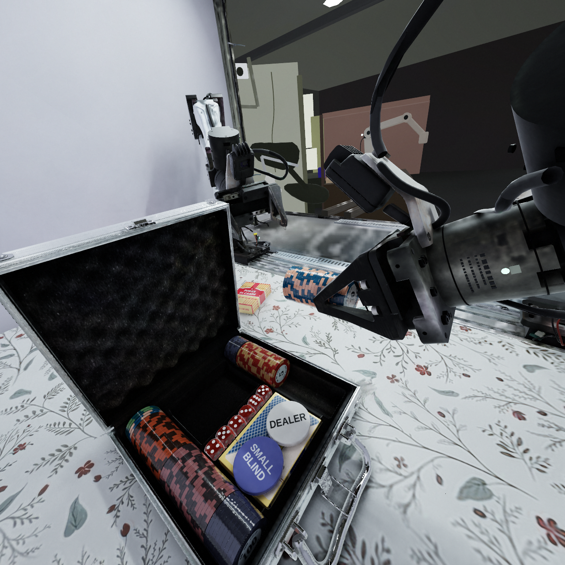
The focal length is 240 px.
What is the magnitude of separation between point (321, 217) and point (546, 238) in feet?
3.256

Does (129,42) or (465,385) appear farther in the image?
(129,42)

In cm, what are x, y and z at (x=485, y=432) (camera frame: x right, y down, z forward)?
(21.6, 16.0, 25.8)

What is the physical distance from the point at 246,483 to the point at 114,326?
0.194m

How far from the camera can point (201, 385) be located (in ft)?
1.083

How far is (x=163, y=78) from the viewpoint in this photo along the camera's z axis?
70.4 cm

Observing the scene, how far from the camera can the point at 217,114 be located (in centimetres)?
60.2

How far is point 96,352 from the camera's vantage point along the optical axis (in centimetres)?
24.2

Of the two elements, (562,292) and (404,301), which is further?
(562,292)

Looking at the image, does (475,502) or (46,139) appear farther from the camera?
(46,139)

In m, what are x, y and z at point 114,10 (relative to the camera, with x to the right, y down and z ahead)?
(-0.412, -0.668, 0.594)

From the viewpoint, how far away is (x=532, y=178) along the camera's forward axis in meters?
0.084

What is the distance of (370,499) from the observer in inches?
8.65

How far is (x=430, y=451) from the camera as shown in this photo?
24.8 centimetres

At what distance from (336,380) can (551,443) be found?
8.43 inches

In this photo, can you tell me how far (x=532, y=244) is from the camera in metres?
0.122

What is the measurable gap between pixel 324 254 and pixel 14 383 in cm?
69.9
